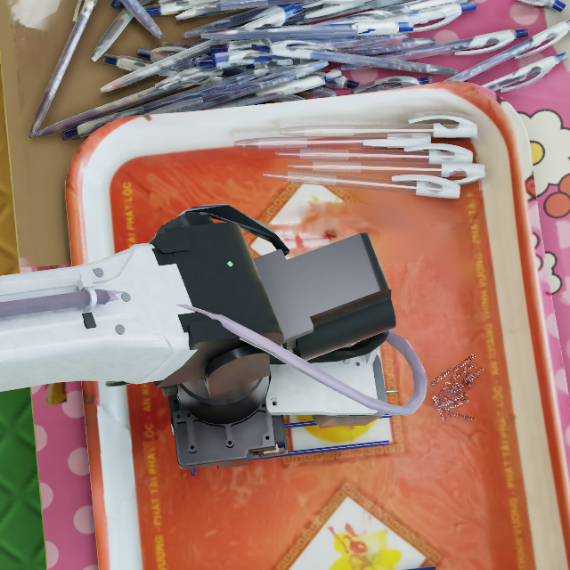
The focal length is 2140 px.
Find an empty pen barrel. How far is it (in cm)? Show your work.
Position in the image: (451, 155)
Opposite edges: (275, 153), (472, 153)
Size in pixels = 472 - 275 = 197 px
True size: about 13.7 cm
Depth = focal length * true size / size in pixels = 2140 * 13.7 / 197 = 148.8 cm
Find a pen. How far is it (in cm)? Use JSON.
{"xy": [565, 28], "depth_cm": 152.1}
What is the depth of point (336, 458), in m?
1.427
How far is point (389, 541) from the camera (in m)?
1.409
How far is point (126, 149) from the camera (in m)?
1.488
